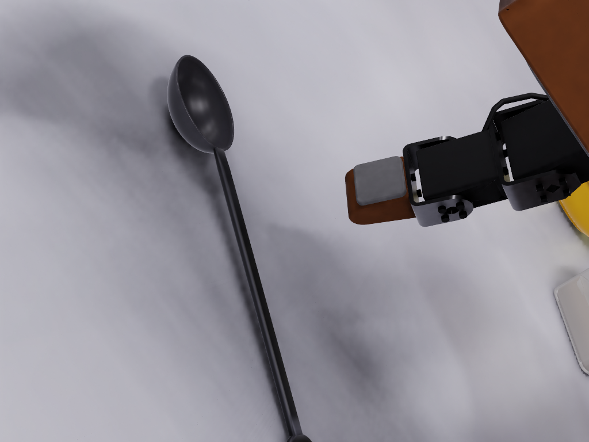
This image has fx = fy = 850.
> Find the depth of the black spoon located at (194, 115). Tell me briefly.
About 43.5 cm from the camera.
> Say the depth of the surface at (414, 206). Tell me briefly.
Roughly 39.6 cm.
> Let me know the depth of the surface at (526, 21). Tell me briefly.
23.3 cm from the camera.
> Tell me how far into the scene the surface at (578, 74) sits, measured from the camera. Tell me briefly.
That's 23.6 cm.
